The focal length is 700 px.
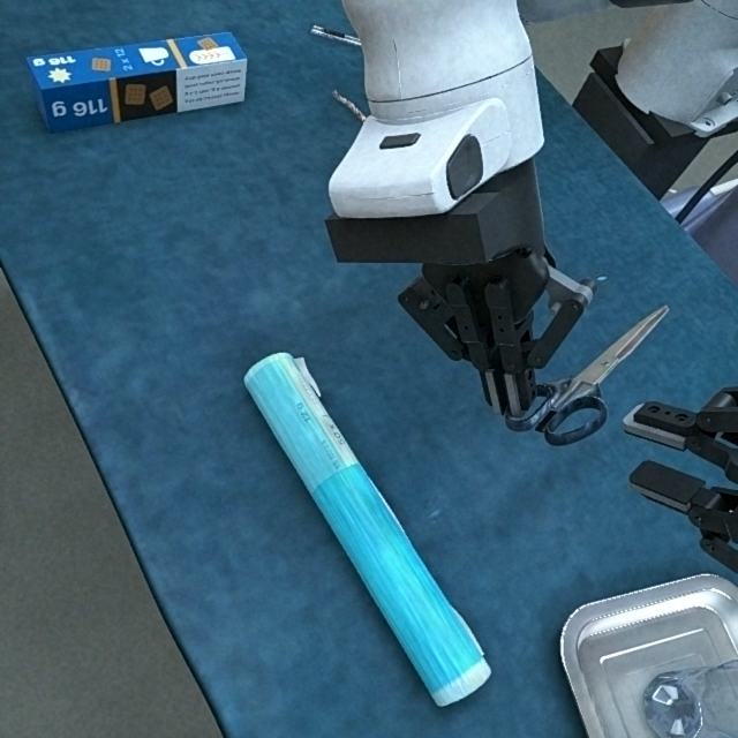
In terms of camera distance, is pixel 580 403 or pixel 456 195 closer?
pixel 456 195

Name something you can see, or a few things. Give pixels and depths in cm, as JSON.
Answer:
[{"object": "blue cookie box", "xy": [112, 88], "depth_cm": 69.9}, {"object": "scissors", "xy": [595, 370], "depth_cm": 48.7}]

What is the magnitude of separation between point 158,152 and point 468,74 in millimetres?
489

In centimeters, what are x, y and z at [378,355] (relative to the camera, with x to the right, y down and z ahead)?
(0.9, -1.3, 66.7)

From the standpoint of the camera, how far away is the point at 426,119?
13.46 inches

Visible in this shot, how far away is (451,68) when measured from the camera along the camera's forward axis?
1.080ft

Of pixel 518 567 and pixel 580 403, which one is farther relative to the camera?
pixel 518 567

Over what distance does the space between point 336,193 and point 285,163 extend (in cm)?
44.7

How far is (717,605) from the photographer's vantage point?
0.607m

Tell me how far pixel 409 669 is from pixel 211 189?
1.621 feet

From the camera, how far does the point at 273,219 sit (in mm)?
720

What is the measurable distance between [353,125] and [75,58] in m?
0.299

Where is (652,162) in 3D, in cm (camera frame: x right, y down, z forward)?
(39.3, -28.7, 97.1)

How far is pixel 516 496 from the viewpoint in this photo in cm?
62.5

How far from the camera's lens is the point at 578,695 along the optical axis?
532 millimetres

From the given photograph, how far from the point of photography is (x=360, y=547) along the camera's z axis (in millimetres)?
532

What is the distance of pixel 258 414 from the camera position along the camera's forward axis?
610 millimetres

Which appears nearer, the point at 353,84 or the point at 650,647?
the point at 650,647
